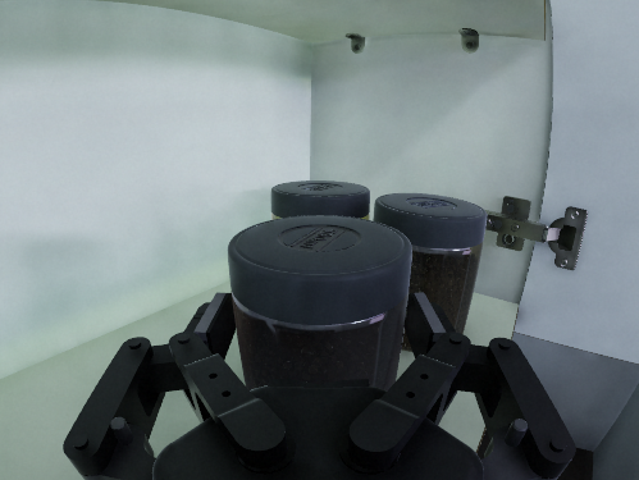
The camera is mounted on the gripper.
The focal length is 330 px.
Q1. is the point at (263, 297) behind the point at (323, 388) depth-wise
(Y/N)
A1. Y.

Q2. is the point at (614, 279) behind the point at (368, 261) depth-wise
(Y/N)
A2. Y.

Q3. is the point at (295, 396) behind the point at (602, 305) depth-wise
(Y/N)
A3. N.

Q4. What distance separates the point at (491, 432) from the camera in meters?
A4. ~0.091 meters.

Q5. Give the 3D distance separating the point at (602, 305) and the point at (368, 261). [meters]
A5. ~0.293 meters.

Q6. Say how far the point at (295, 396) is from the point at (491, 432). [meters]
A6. ~0.069 meters.

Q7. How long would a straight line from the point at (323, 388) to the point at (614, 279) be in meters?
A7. ~0.318 meters.

